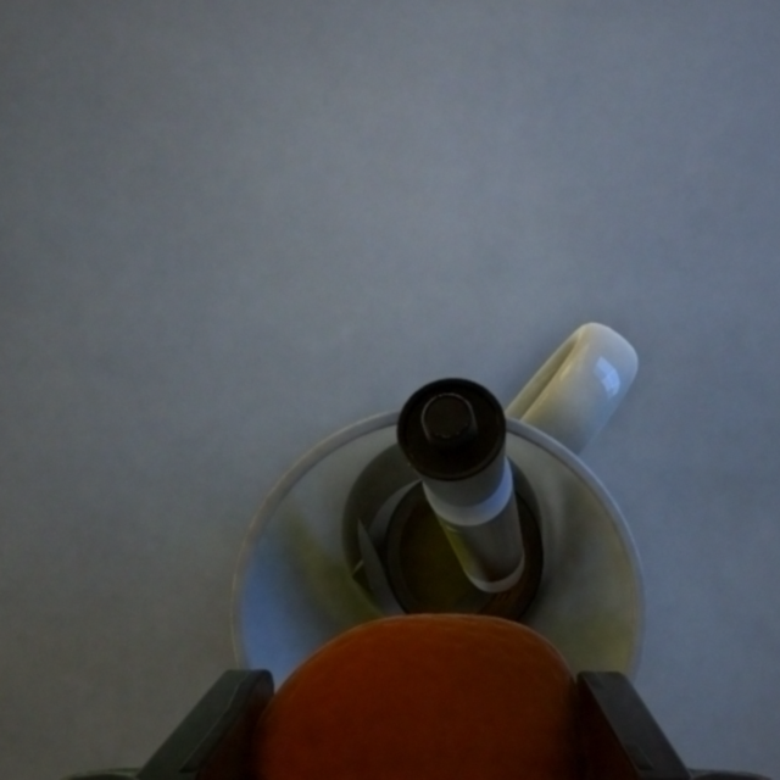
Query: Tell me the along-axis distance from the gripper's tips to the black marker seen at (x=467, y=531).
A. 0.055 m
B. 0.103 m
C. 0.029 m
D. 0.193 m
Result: A
